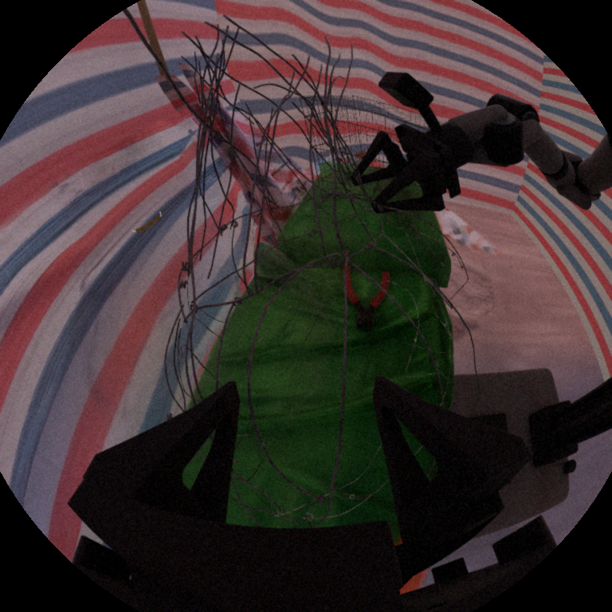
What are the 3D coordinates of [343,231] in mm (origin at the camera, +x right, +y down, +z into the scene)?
(92, -185, 571)

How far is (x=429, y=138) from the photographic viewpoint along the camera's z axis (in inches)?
7.27

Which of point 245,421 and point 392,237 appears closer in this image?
point 245,421

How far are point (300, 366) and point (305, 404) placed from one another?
7.0 cm

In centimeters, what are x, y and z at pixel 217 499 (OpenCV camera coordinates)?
(-3.5, 7.7, 6.9)

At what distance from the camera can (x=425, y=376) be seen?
0.367 metres

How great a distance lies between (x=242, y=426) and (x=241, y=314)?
0.239m

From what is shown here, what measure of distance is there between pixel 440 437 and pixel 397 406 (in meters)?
0.030

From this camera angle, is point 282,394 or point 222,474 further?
point 282,394

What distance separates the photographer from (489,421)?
43.5 centimetres

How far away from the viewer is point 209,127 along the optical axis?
8.6 centimetres

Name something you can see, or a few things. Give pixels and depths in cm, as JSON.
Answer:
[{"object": "red handled pliers", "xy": [366, 316], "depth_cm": 45.2}]

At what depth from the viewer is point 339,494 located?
10.47 inches

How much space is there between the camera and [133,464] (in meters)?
0.037

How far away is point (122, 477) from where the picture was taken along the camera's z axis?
0.104ft

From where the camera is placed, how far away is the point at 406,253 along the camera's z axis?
0.503 meters

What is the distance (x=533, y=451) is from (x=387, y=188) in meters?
0.739

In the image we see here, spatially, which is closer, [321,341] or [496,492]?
[496,492]
